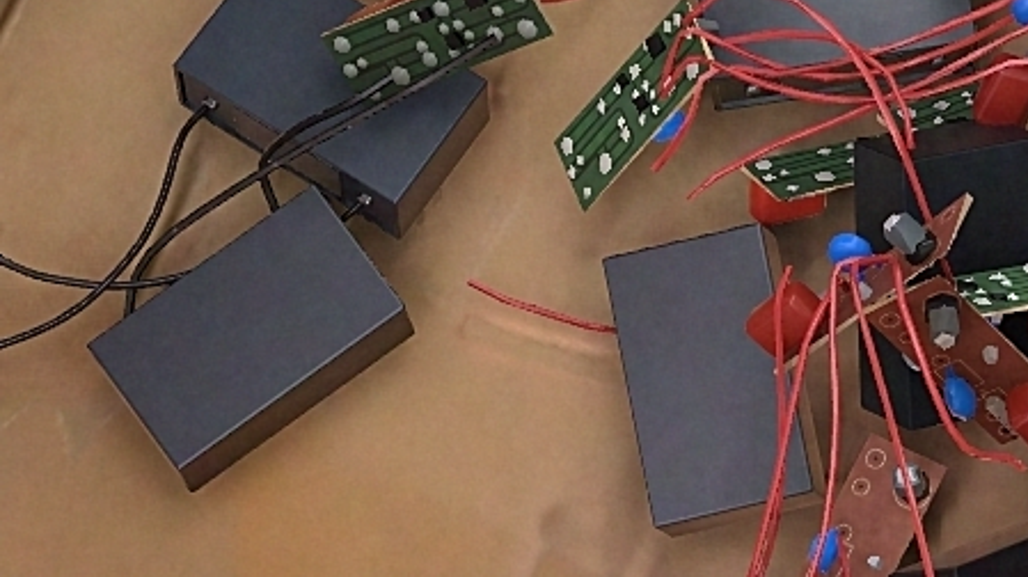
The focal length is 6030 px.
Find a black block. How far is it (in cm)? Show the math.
Position in the image: (236, 381)
Edge pixels: (137, 420), (368, 254)
Span in pixels = √((368 − 137)² + (420 − 254)²) = 284 px
Physical span ≈ 4.8 cm
Depth = focal length × physical span ÷ span in pixels = 6030 × 4.8 ÷ 284 = 101.9 cm
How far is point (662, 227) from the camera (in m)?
1.063
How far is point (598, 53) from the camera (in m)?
1.074
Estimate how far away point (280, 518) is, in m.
1.043
